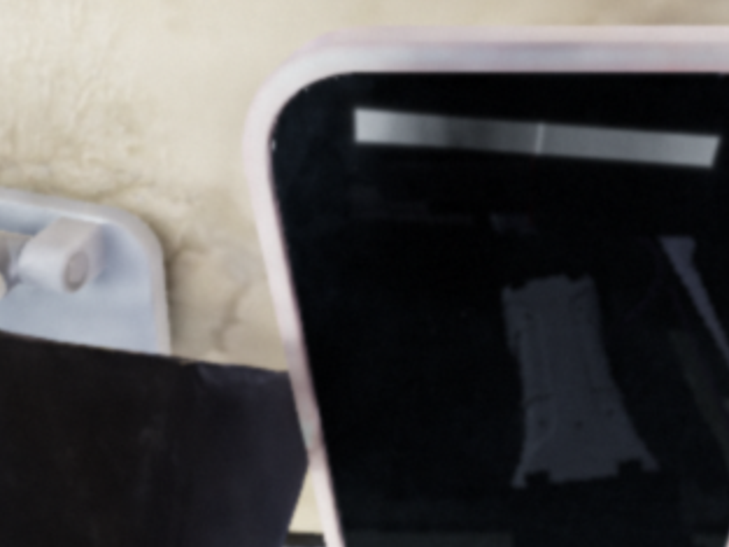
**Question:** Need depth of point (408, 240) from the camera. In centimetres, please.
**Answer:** 8.0 centimetres

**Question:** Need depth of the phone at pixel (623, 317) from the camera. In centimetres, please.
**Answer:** 8.1 centimetres

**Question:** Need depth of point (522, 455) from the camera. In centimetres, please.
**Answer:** 9.7 centimetres

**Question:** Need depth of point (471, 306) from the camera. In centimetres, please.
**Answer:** 8.4 centimetres

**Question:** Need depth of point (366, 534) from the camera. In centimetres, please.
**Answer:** 11.3 centimetres

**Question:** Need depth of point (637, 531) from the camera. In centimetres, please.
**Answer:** 10.3 centimetres

